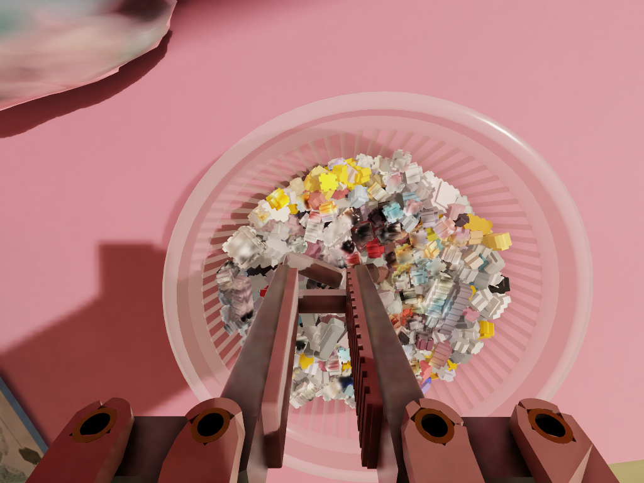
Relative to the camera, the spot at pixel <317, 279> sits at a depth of 13 cm.
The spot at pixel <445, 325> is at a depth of 14 cm.
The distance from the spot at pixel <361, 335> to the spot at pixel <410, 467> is 3 cm.
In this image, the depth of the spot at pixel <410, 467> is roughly 4 cm.
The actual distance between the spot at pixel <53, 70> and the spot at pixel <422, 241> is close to 15 cm.
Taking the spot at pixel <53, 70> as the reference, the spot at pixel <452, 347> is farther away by 4 cm.
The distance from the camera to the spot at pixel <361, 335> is 8 cm.
